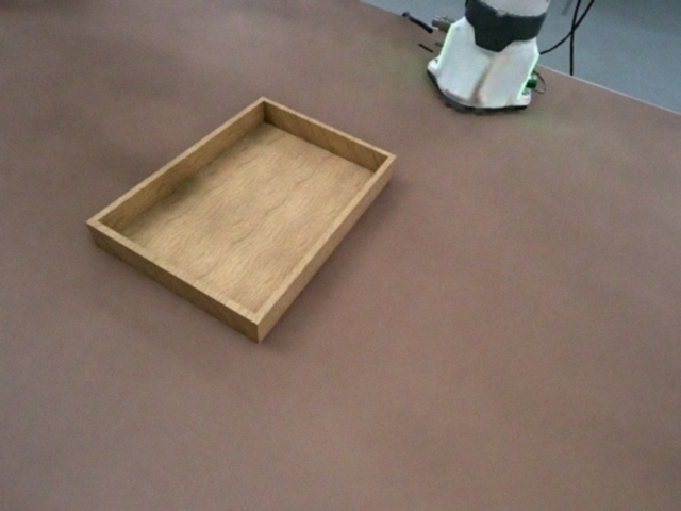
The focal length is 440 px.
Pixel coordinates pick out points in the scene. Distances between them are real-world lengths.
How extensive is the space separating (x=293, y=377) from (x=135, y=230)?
24.9cm

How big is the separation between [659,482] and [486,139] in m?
0.49

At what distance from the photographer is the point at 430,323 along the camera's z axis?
47.0cm

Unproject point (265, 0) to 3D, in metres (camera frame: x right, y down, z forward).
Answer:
(-0.157, -0.535, 0.925)

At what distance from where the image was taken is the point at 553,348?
0.47 metres

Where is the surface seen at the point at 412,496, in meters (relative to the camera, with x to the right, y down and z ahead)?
(0.059, 0.198, 0.362)

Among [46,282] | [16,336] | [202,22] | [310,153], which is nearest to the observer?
[16,336]

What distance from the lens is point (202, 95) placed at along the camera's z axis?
684mm

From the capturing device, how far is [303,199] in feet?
1.83

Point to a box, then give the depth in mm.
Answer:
(229, 243), 501 mm

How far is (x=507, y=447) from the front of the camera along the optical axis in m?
0.40

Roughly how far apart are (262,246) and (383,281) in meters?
0.14

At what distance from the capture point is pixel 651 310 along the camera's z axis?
517 millimetres

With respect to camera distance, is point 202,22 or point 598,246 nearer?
point 598,246

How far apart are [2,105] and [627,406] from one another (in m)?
0.85

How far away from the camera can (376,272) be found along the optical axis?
505 mm

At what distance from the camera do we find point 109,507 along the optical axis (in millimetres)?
333

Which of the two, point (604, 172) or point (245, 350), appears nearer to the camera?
point (245, 350)
